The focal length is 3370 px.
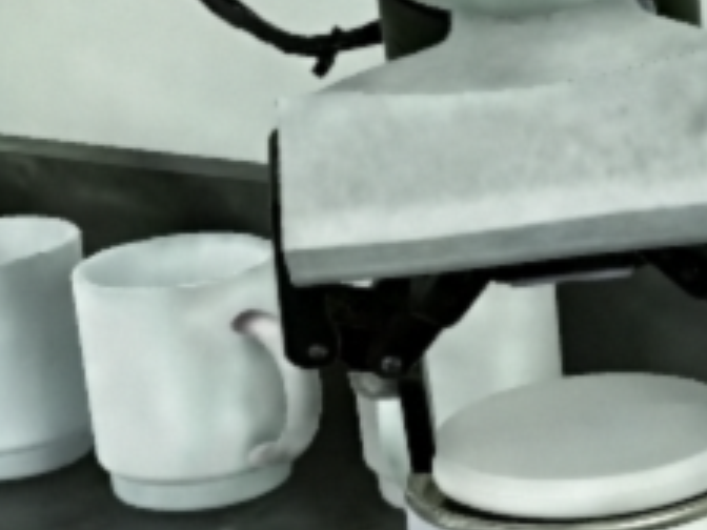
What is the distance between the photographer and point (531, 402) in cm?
90.3

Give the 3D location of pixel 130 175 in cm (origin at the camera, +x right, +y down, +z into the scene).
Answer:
(-9.3, -3.8, 141.5)

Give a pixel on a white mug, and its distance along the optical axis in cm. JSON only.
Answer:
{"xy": [20, 354], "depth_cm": 131.8}

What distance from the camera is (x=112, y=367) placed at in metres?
1.27

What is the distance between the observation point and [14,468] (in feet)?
4.37

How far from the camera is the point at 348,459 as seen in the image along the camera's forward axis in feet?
4.33

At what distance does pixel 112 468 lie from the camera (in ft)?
4.21

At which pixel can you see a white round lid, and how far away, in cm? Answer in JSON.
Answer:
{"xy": [648, 433], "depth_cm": 87.0}

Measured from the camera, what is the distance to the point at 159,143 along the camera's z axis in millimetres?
1433

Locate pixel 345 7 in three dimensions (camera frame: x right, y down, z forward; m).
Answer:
(-0.003, -0.102, 1.338)

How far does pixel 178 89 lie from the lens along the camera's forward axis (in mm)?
1416

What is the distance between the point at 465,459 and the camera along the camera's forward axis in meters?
0.87
